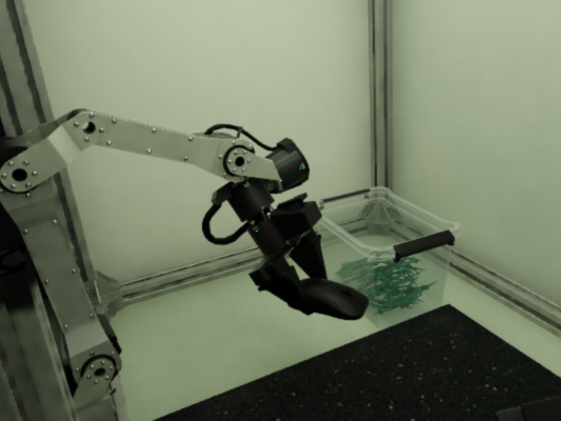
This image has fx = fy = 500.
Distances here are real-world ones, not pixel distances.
point (75, 205) distance from point (39, 18) ... 0.33 meters
the computer mouse at (353, 308) → point (117, 381) length ... 0.39 meters
deeper of point (448, 123) and the computer mouse at (353, 308) ... Point (448, 123)
depth of point (117, 381) ... 0.78 meters
